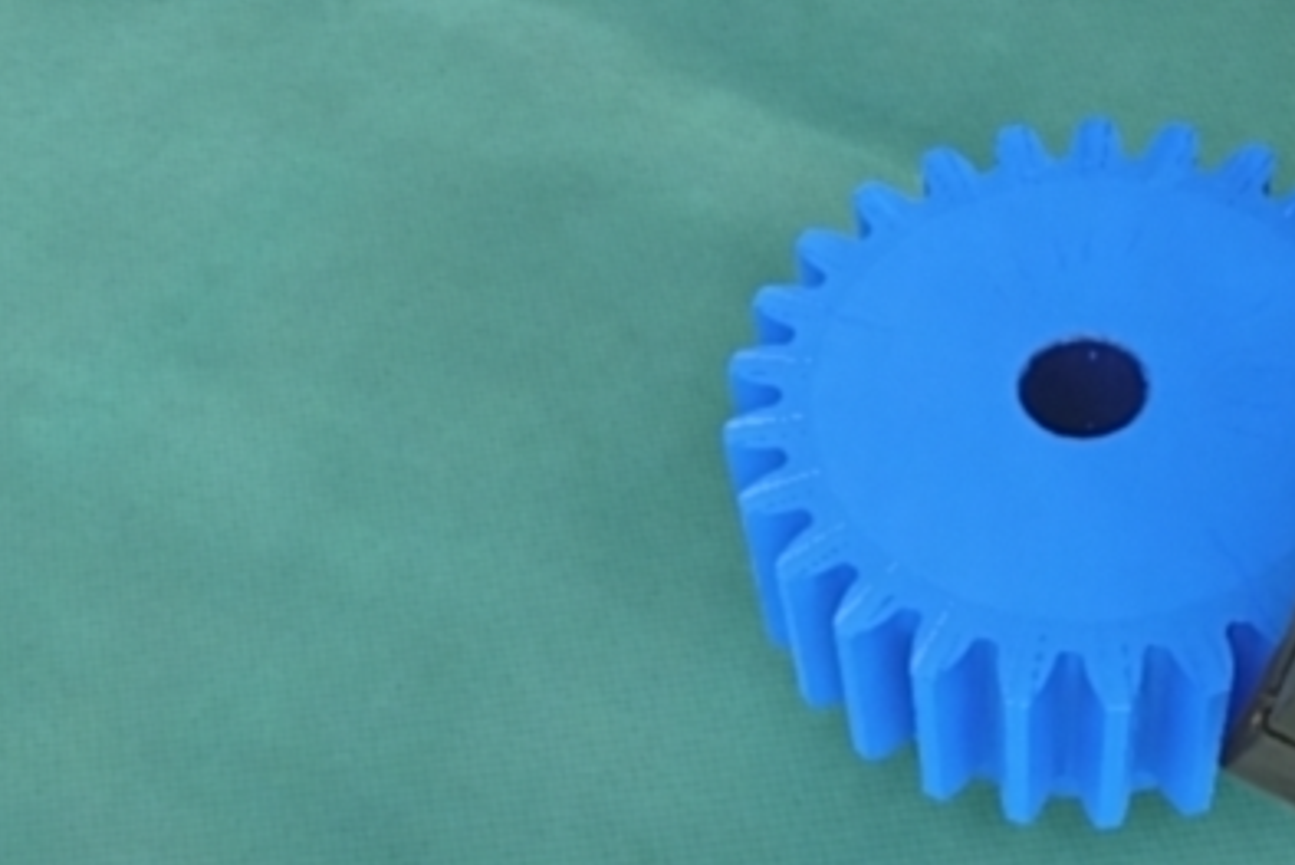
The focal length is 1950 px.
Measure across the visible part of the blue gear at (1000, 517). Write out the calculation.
Physical span ≈ 8.3 cm
Opposite edges: (880, 756), (1194, 132)
Span in pixels = √((1194 - 880)² + (756 - 132)²) = 699 px
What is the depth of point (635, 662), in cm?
27.1
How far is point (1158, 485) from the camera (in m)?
0.210
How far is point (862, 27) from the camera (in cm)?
32.5
